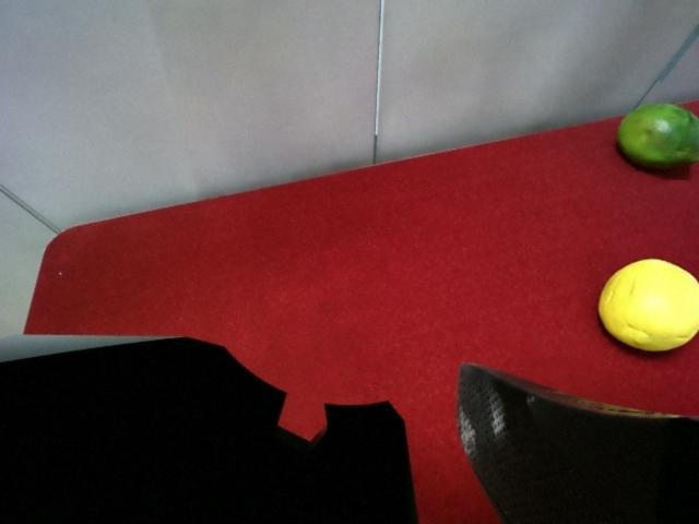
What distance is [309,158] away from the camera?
415mm

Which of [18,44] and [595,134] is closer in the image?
[18,44]

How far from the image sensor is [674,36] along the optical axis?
0.407 m

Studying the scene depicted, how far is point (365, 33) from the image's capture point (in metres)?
0.313

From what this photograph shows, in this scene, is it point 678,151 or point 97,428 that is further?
point 678,151

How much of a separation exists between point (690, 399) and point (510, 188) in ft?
0.809

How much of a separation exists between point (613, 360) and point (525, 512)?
297 mm

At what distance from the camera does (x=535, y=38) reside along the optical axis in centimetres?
36.2

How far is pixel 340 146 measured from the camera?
1.357 ft

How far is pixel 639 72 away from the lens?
44.1 centimetres

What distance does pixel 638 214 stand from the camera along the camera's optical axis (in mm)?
368

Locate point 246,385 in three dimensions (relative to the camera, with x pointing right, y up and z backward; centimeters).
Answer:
(-0.5, -0.6, -1.7)

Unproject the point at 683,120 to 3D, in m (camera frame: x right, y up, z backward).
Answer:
(0.350, 0.148, -0.354)

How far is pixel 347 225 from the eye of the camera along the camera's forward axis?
0.372 meters

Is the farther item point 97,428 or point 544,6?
point 544,6

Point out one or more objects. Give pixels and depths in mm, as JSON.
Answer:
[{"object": "yellow lemon", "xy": [660, 317], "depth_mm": 248}, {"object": "green lime", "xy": [653, 124], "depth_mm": 366}]

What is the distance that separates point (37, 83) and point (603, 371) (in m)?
0.528

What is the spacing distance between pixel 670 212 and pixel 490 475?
442 mm
